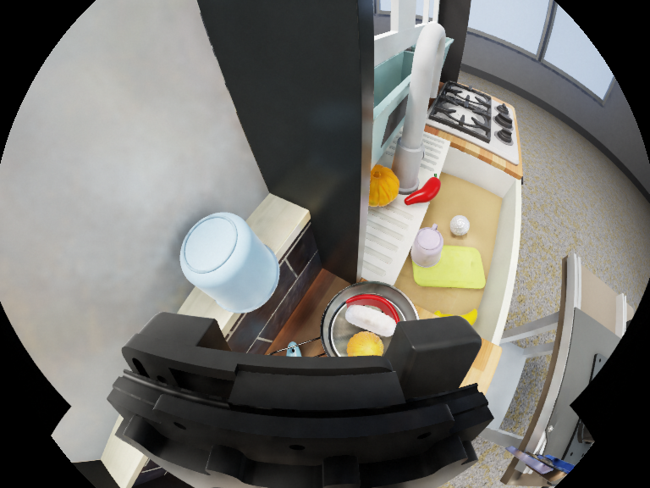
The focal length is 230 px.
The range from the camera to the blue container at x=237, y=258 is 10.4cm.
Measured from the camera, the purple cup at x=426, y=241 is 31.5cm away.
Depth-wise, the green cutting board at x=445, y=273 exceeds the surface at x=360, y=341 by 13.5cm.
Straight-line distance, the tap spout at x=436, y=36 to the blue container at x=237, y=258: 25.5cm.
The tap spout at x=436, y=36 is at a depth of 13.7cm.
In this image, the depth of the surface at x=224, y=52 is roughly 7.9cm.
